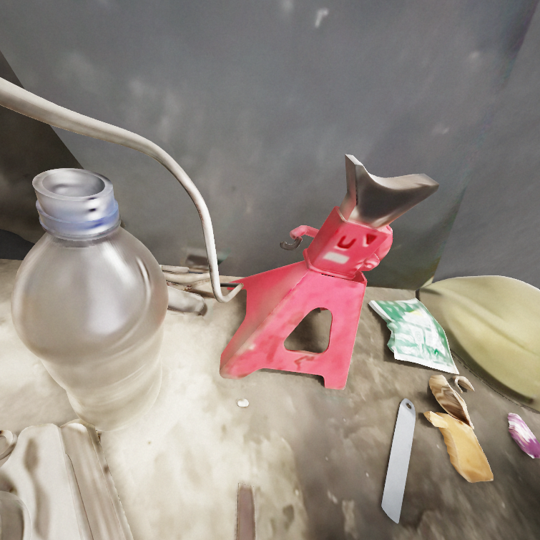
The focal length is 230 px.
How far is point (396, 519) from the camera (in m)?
0.261
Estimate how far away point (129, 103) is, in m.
0.242
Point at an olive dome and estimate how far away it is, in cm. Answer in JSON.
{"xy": [523, 365], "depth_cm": 43.2}
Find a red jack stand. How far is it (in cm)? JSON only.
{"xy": [307, 282], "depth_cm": 27.7}
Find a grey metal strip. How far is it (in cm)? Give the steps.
Location: (403, 426)
Opposite edges: (389, 517), (409, 400)
Apparent span = sqrt((409 - 389)^2 + (517 - 400)^2) = 119 px
True span ≈ 16.3 cm
Depth = focal length * true span / apparent span = 230 * 16.3 / 119 = 31.5 cm
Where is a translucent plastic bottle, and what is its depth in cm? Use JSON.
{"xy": [84, 321], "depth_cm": 11.2}
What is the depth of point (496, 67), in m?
0.276
